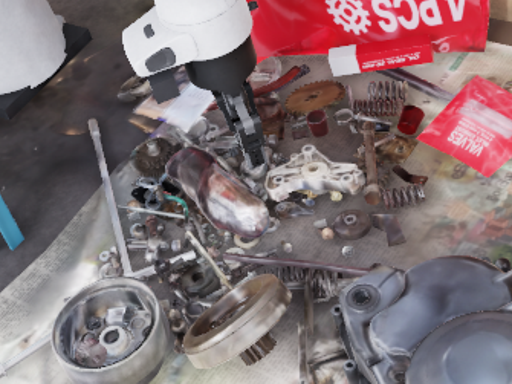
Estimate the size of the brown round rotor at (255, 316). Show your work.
True span ≈ 11.1 cm
Opposite edges: (193, 363), (290, 291)
Span in pixels = √((290 − 193)² + (363 − 291)²) = 121 px
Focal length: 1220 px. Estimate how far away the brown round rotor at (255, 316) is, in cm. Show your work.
Distance = focal length × true span ÷ span in pixels = 1220 × 11.1 ÷ 121 = 111.9 cm
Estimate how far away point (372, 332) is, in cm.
105.5
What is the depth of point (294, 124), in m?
1.388
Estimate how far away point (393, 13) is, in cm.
138.6
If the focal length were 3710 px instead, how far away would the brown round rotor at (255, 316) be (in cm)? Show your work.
Distance = focal length × true span ÷ span in pixels = 3710 × 11.1 ÷ 121 = 340.3 cm
